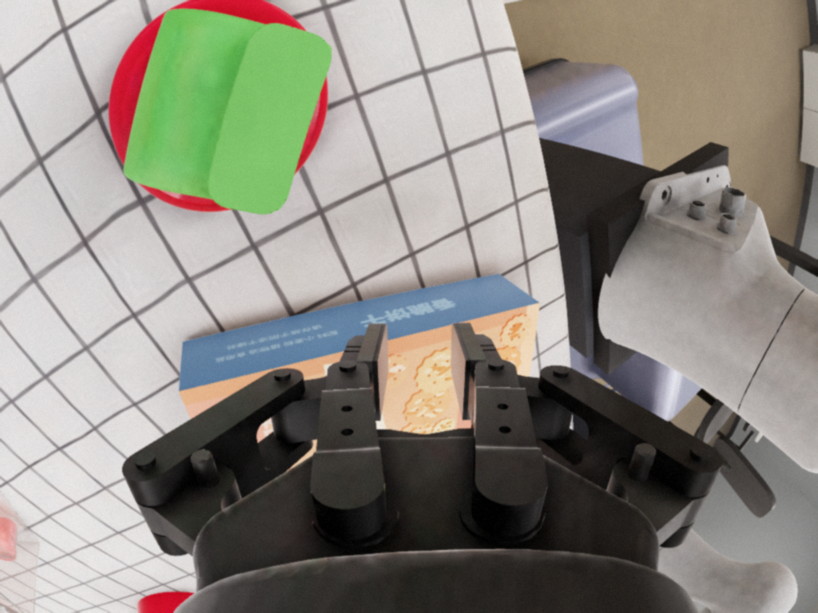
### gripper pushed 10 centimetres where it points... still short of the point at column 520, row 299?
No.

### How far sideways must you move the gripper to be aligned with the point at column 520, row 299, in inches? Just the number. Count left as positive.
-2.4

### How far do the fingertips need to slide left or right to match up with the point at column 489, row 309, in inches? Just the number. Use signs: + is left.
-1.6

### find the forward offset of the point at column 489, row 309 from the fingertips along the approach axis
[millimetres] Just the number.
74

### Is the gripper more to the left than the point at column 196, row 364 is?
No.

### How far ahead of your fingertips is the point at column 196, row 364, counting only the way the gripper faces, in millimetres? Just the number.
22

